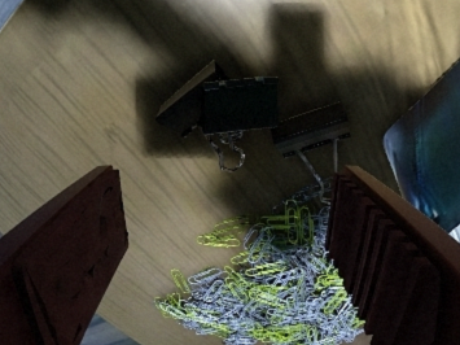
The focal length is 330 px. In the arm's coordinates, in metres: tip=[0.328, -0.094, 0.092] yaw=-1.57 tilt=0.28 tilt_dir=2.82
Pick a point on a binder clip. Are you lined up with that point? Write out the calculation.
Binder clip: pixel (240, 104)
Going straight down, the gripper lands at: (244, 91)
Offset right in the image ~ -0.002 m
Offset up in the image ~ -0.005 m
Image right, in the arm's axes = (cos(yaw), sin(yaw)) = (cos(-1.57), sin(-1.57)) = (0.001, -1.000)
Image up, in the arm's axes = (-sin(yaw), cos(yaw)) = (1.000, 0.001)
Move = offset right * image right + offset up * image up = -0.002 * (0.001, -1.000) + (-0.005) * (1.000, 0.001) = (-0.005, 0.002) m
Target = tip + move = (0.328, -0.094) + (-0.005, 0.002) = (0.323, -0.092) m
Length of the move = sqrt((-0.005)**2 + 0.002**2) = 0.005 m
Lined up (within 0.02 m)? 0.005 < 0.02, so yes
